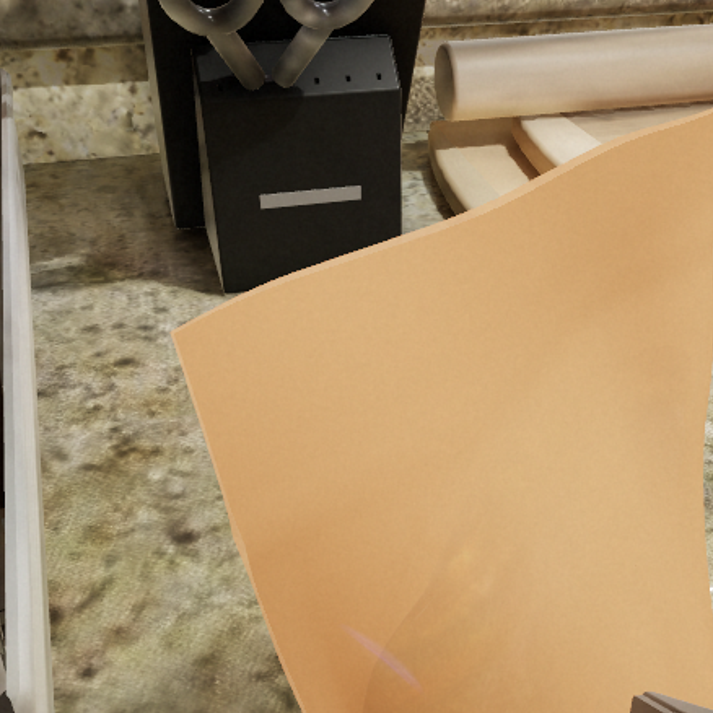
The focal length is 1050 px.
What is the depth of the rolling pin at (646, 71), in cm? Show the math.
Physical span ≈ 4.8 cm
Opposite edges: (644, 27), (649, 105)
Span in the image = √((649 - 644)² + (105 - 27)²) = 78 px
Distance from the camera = focal length · physical span / span in the image = 1050 · 4.8 / 78 = 64.6 cm
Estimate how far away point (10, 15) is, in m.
0.620
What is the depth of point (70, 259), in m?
0.575
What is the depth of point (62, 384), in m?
0.468
